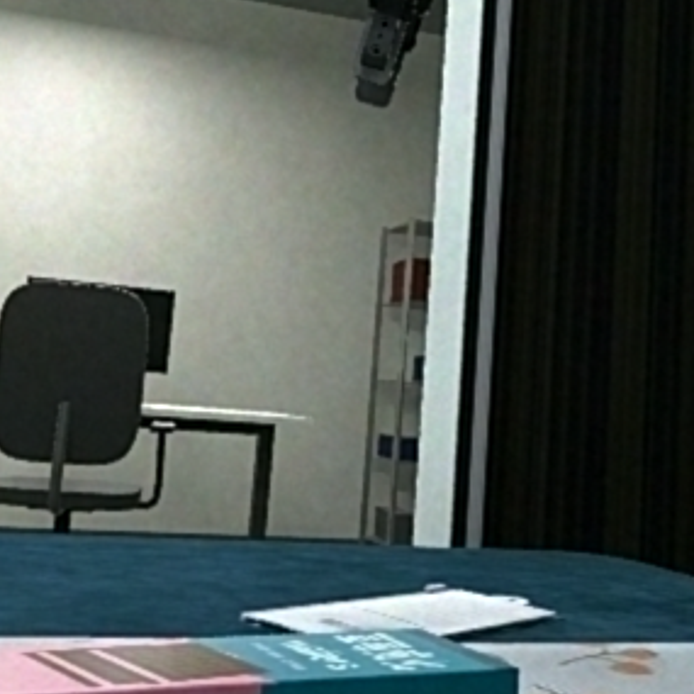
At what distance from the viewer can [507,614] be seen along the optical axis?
2.125ft

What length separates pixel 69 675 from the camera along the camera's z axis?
28.5 centimetres

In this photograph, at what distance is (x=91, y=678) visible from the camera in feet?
0.93

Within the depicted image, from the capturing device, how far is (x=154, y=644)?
325mm

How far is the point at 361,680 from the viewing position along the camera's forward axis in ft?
1.00

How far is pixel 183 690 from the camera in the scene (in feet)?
0.93

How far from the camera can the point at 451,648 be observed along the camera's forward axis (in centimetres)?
34.7

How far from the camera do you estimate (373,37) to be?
58.6cm

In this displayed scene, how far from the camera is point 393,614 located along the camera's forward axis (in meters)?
0.62
